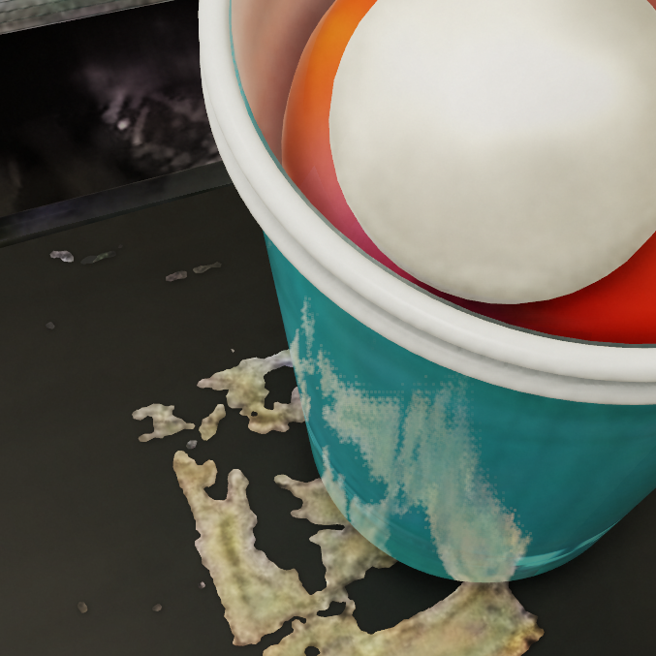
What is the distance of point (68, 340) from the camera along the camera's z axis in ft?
0.979

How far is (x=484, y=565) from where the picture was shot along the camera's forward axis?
26.0cm

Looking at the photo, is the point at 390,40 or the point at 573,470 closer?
the point at 390,40

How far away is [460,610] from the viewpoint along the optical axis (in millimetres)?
277

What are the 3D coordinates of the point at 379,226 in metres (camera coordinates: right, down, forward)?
(0.005, -0.011, 0.165)

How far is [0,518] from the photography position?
0.923ft

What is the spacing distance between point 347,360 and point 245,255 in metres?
0.112

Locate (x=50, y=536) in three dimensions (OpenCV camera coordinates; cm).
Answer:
(-5.0, 3.7, 28.0)

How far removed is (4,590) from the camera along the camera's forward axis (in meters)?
0.275

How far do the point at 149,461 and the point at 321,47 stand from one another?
110 mm

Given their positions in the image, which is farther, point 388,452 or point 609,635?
point 609,635

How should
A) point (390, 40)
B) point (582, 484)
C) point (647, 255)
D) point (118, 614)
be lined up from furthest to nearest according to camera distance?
point (118, 614) → point (582, 484) → point (647, 255) → point (390, 40)

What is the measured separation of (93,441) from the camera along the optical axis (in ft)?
0.948

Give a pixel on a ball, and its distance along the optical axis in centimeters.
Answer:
(519,158), 15.3 centimeters

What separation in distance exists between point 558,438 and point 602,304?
0.73 inches

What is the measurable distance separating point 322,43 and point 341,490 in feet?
0.290

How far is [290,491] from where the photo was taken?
0.286 m

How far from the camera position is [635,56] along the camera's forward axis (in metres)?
0.156
